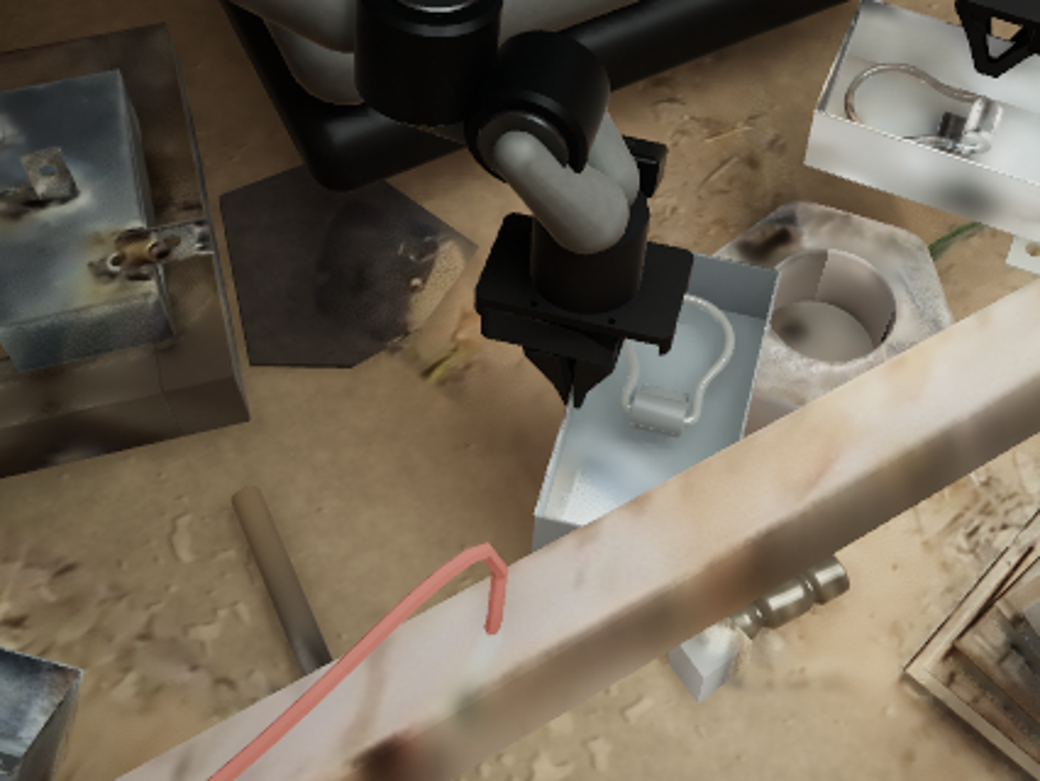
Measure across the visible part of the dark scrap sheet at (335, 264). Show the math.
True size: about 16.8 cm
Opposite edges: (234, 283), (470, 239)
Apparent size = sqrt((470 - 234)^2 + (283 - 239)^2) = 240 px
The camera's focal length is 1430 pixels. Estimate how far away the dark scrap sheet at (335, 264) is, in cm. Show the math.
Depth = focal length * true size / apparent size = 1430 * 16.8 / 240 = 100.1 cm
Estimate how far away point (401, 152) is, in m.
0.96
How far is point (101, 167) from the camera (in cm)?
90.8
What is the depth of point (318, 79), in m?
0.90
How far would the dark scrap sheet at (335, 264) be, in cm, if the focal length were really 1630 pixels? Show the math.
Depth = focal length * true size / apparent size = 1630 * 16.8 / 240 = 114.1 cm
